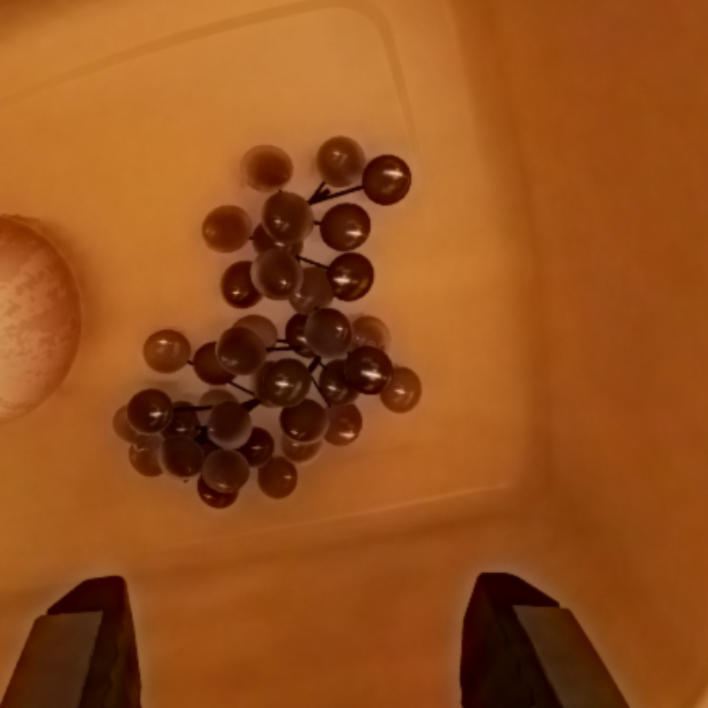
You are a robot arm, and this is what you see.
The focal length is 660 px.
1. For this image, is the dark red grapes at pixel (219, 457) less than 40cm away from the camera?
Yes
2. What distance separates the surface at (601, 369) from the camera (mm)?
The camera sees the surface at (601, 369) at a depth of 199mm.
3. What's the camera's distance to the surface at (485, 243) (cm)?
The range from the camera to the surface at (485, 243) is 24cm.
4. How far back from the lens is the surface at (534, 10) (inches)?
The surface at (534, 10) is at a depth of 7in.
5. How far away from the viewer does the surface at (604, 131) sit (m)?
The z-distance from the camera to the surface at (604, 131) is 0.16m.
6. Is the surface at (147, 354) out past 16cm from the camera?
Yes
